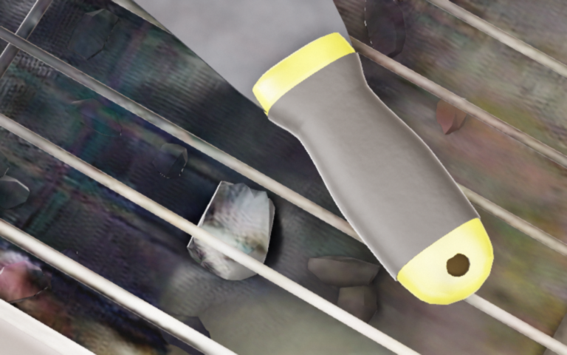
The metal scraper at (389, 189) sits 64.4 centimeters from the camera.
The estimated depth of the wire grill grate at (187, 137) from the camera is 66.9 centimeters.
The range from the camera to the spot at (526, 248) is 71.7 centimeters.
distance from the wire grill grate at (187, 137) to the metal scraper at (389, 189) is roughly 6.6 centimeters
